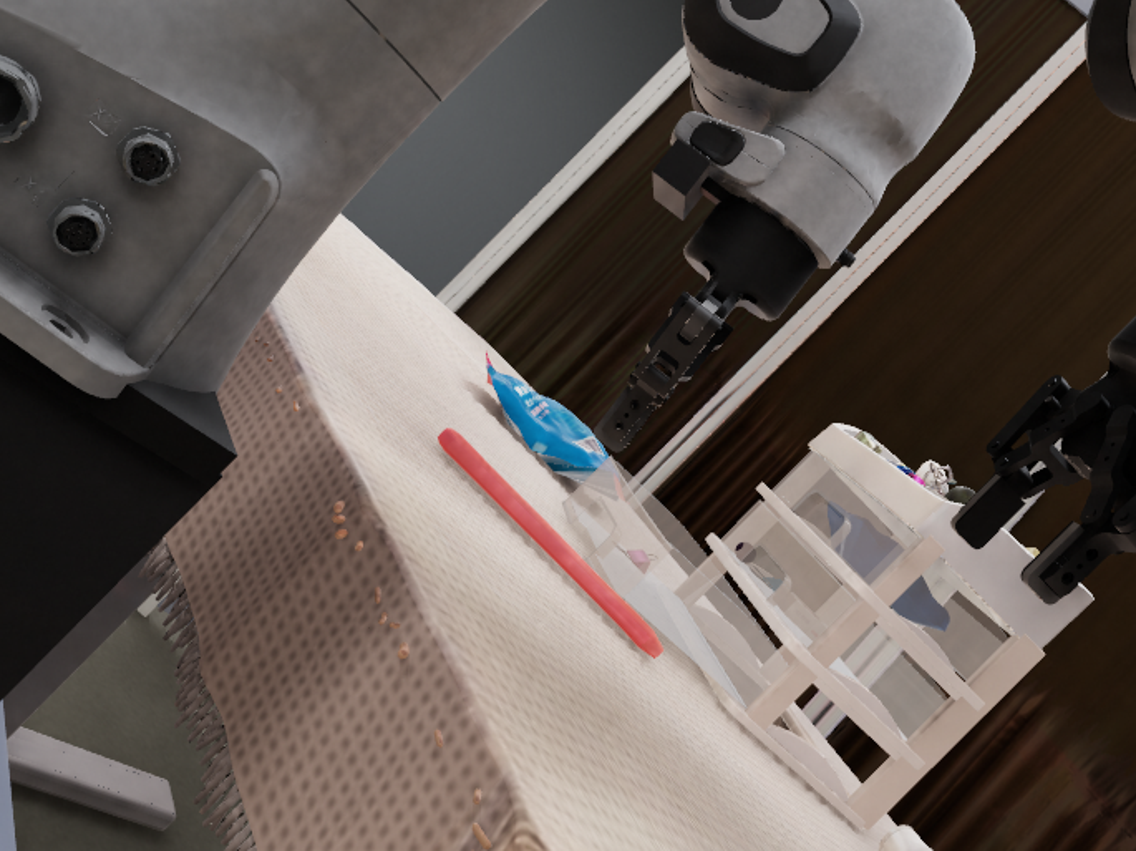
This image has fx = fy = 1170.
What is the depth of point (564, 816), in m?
0.407
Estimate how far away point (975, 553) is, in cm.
82.4
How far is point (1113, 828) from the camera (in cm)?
131.0
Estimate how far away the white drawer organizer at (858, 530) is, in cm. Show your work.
Physical size ≈ 20.8 cm
Edges: (705, 676), (906, 475)
Apparent size = √((906 − 705)² + (676 − 475)²) = 284 px
Distance from the camera = focal length × physical size / apparent size = 1170 × 20.8 / 284 = 85.7 cm
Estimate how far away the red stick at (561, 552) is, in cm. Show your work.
Physical size ≈ 19.8 cm
Edges: (442, 431), (660, 653)
Apparent size = √((660 − 442)² + (653 − 431)²) = 311 px
Distance from the camera = focal length × physical size / apparent size = 1170 × 19.8 / 311 = 74.5 cm
